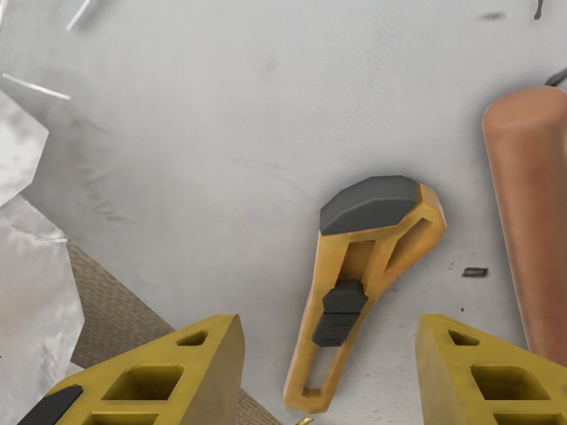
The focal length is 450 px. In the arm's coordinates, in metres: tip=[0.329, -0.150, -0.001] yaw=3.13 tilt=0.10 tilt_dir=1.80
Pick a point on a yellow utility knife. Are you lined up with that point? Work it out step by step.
Yellow utility knife: pixel (374, 237)
Going straight down, the gripper lands at: (327, 190)
Offset right in the picture ~ 0.015 m
Offset up in the picture ~ -0.010 m
Picture right, in the arm's axes = (cos(yaw), sin(yaw)) = (cos(3.13), sin(3.13)) = (-1.000, 0.012)
Picture up, in the arm's axes = (-sin(yaw), cos(yaw)) = (-0.012, -1.000)
Move = offset right * picture right + offset up * picture up = 0.015 * (-1.000, 0.012) + (-0.010) * (-0.012, -1.000) = (-0.015, 0.010) m
New position = tip + move = (0.329, -0.150) + (-0.015, 0.010) = (0.314, -0.140) m
Length of the move = sqrt((-0.015)**2 + 0.010**2) = 0.018 m
Lined up (within 0.02 m)? 0.018 < 0.02, so yes
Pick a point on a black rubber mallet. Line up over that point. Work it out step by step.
Black rubber mallet: pixel (528, 149)
Going straight down, the gripper lands at: (327, 190)
Offset right in the picture ~ 0.050 m
Offset up in the picture ~ 0.027 m
Picture right, in the arm's axes = (cos(yaw), sin(yaw)) = (cos(3.13), sin(3.13)) = (-1.000, 0.012)
Picture up, in the arm's axes = (-sin(yaw), cos(yaw)) = (-0.012, -1.000)
Move = offset right * picture right + offset up * picture up = 0.050 * (-1.000, 0.012) + 0.027 * (-0.012, -1.000) = (-0.050, -0.026) m
New position = tip + move = (0.329, -0.150) + (-0.050, -0.026) = (0.279, -0.176) m
Length of the move = sqrt((-0.050)**2 + (-0.026)**2) = 0.056 m
Lined up already (within 0.02 m)? 0.056 >= 0.02, so no
